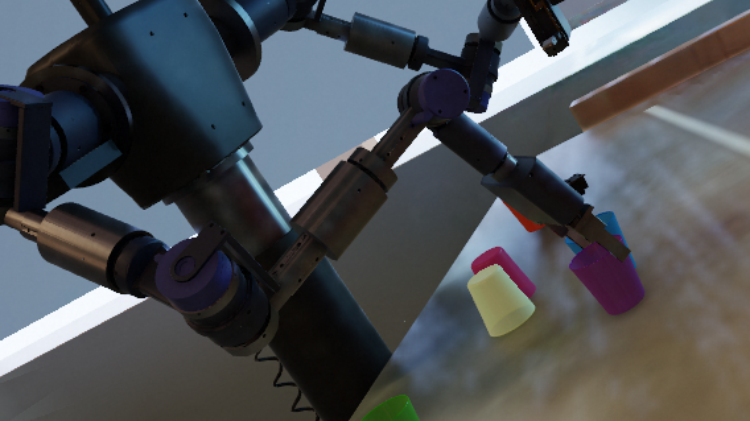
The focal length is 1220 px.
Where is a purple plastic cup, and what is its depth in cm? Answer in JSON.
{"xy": [610, 273], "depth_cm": 155.6}
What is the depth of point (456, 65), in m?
2.35
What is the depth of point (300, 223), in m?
1.38
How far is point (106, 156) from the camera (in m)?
1.68
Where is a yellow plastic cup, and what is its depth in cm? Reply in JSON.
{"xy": [501, 298], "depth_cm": 175.6}
